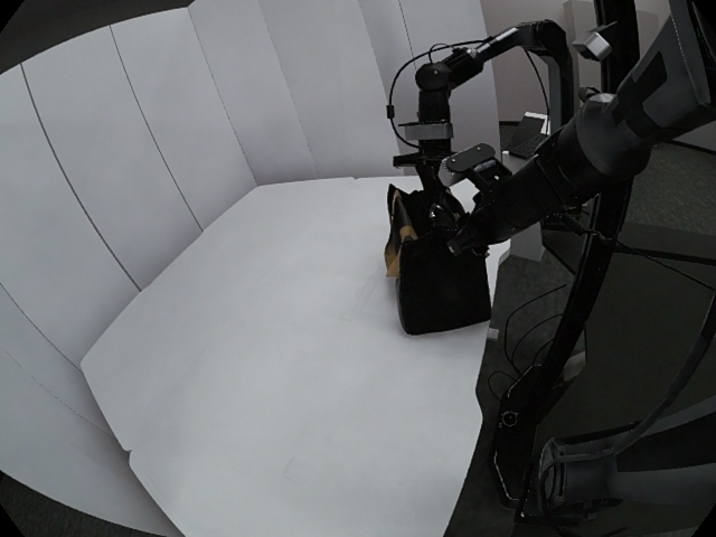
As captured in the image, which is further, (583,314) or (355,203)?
(355,203)

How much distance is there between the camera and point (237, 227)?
1.095m

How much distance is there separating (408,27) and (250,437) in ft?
5.196

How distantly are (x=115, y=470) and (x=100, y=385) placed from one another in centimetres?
35.3

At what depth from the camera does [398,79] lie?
994mm

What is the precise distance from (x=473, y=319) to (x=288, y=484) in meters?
0.405

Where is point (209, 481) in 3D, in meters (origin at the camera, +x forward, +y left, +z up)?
(0.365, 0.252, -0.362)

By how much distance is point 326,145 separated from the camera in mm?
1152

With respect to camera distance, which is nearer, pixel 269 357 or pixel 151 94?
pixel 269 357

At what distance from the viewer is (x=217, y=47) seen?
0.971 m

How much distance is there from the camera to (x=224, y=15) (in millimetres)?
843

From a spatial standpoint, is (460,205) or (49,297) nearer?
(460,205)

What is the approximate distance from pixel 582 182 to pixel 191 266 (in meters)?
1.107

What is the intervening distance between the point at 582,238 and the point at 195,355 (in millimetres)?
954

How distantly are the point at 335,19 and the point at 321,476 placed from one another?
3.964 feet

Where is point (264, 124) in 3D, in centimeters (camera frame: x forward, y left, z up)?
(119.6, 42.8, 65.9)

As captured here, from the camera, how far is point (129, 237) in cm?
90.8

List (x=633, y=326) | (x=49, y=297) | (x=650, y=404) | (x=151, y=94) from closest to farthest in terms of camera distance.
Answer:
(x=650, y=404) < (x=633, y=326) < (x=49, y=297) < (x=151, y=94)

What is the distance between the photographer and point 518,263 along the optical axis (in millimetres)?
1561

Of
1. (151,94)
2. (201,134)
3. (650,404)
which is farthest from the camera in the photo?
(201,134)

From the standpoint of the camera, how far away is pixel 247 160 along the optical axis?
1389 millimetres

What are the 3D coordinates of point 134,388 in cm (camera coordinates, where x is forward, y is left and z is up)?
(56.2, 57.4, -30.9)

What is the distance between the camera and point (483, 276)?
1.406 ft
